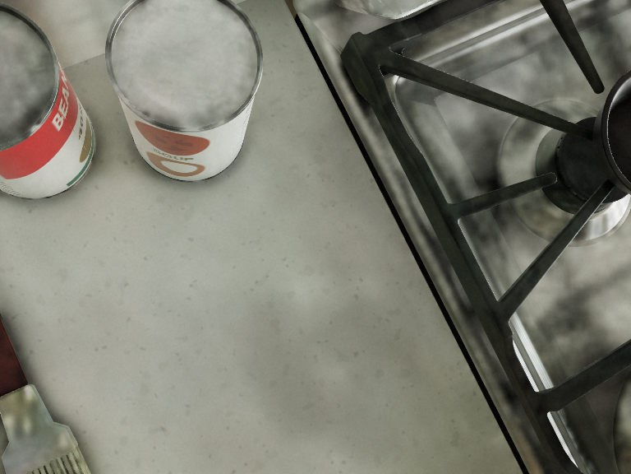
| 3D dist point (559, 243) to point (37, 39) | 31.9cm |
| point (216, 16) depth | 30.0cm |
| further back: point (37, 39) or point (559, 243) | Point (559, 243) |
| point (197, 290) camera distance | 38.8cm |
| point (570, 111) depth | 48.4cm |
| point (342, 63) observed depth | 41.9cm |
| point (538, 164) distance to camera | 46.2cm |
